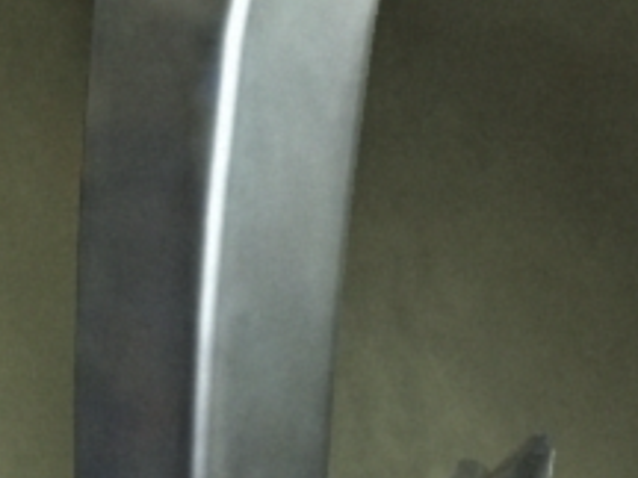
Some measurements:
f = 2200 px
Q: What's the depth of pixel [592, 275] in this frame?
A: about 11.4 centimeters
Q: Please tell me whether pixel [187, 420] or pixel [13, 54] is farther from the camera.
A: pixel [13, 54]
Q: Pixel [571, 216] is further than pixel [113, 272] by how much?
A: about 2.6 centimeters
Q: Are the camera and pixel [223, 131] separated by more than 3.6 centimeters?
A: yes
